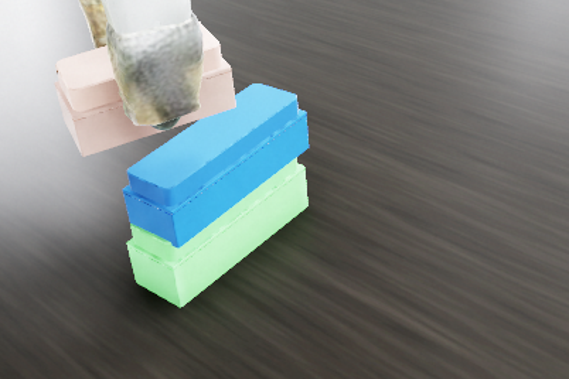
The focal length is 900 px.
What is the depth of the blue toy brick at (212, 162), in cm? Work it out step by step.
Physical span ≈ 5.8 cm
Endpoints: (133, 224), (297, 98)
Span in pixels = √((297 − 133)² + (224 − 98)²) = 207 px
Distance from the camera = focal length × physical span / span in pixels = 900 × 5.8 / 207 = 25.2 cm
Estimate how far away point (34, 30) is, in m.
0.41
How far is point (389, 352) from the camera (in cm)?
22.2
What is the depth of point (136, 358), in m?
0.23
